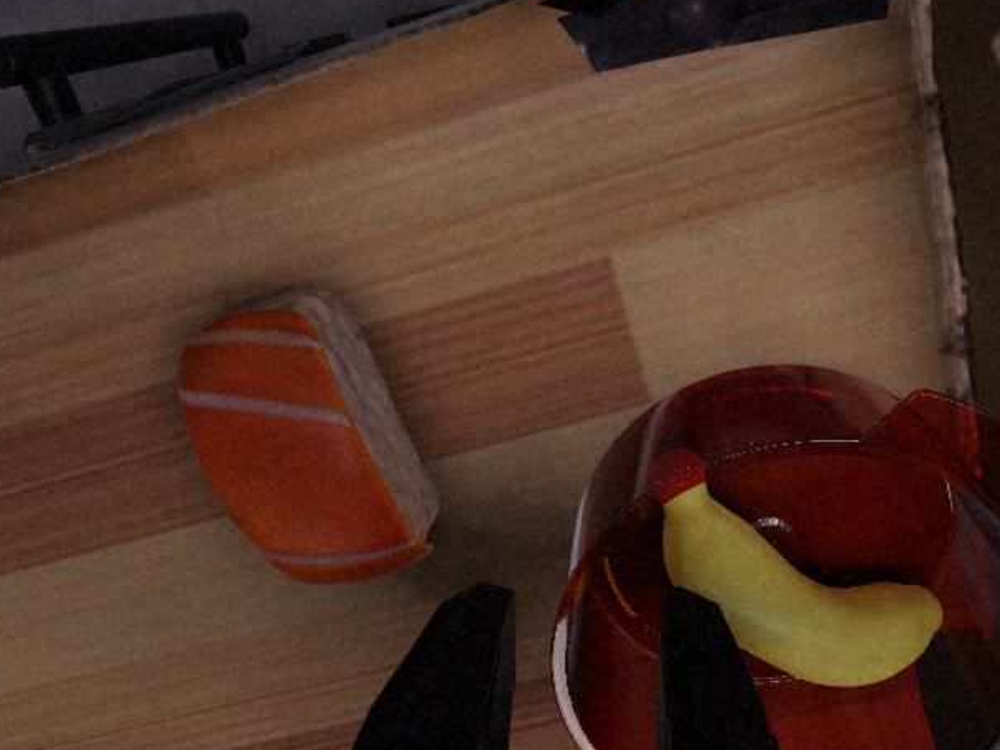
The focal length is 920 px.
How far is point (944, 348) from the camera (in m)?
0.174
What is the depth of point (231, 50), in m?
0.429
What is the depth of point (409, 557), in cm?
17.0
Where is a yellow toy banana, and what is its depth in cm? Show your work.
Pixel: (890, 638)
Edge pixels: (662, 538), (915, 658)
Size in pixels = √((915 − 662)² + (658 − 538)²) = 280 px
Real size ≈ 5.7 cm
Depth = focal length × real size / size in pixels = 920 × 5.7 / 280 = 18.7 cm
